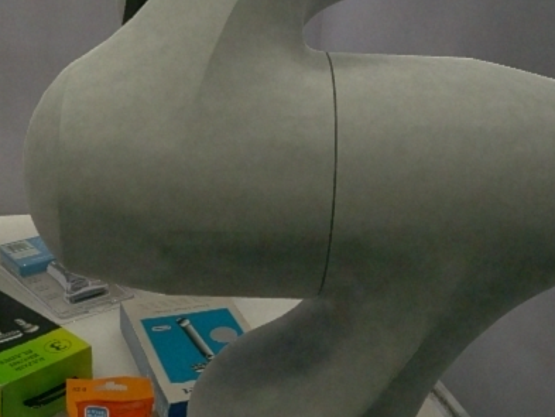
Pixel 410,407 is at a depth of 0.398 meters.
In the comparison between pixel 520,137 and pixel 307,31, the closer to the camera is pixel 520,137.
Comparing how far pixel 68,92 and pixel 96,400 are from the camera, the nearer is pixel 68,92.
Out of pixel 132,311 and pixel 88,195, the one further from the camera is pixel 132,311.
